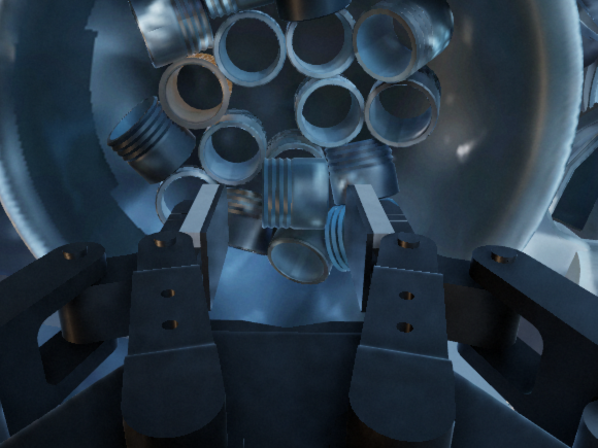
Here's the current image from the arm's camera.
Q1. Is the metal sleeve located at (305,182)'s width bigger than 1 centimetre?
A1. Yes.

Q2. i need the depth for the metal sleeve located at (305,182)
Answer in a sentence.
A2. That's 19.1 centimetres.

